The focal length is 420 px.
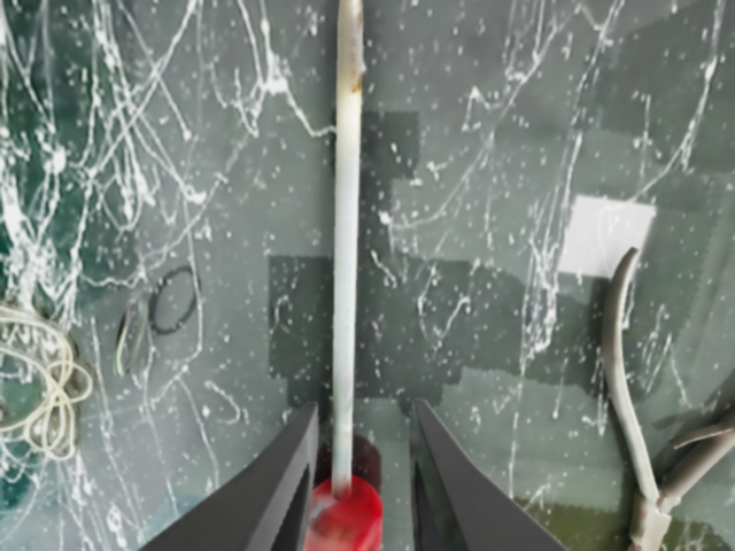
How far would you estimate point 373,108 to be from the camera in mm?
95

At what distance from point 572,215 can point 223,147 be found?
0.09 meters

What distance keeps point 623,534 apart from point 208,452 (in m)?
0.13

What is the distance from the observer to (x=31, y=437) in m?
0.12

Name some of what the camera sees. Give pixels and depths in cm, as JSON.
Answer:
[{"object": "thin coiled strand", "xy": [47, 403], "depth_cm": 11.7}, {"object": "pliers", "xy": [651, 515], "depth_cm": 11.8}, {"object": "red handled screwdriver", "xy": [342, 510], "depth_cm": 10.9}]

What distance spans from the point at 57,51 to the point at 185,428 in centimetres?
9.9

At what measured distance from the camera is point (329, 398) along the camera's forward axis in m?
0.12

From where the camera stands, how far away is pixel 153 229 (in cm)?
10.4

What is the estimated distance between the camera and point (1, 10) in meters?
0.09

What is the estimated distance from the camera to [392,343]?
0.365 feet

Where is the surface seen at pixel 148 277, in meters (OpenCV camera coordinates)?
(-0.056, 0.000, 0.107)

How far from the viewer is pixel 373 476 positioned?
123 mm

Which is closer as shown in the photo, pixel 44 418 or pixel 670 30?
pixel 670 30

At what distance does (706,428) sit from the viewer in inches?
4.46

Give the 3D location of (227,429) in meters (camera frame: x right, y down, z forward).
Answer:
(-0.040, 0.044, 0.120)

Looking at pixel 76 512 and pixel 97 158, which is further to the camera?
pixel 76 512

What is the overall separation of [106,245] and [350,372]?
69mm
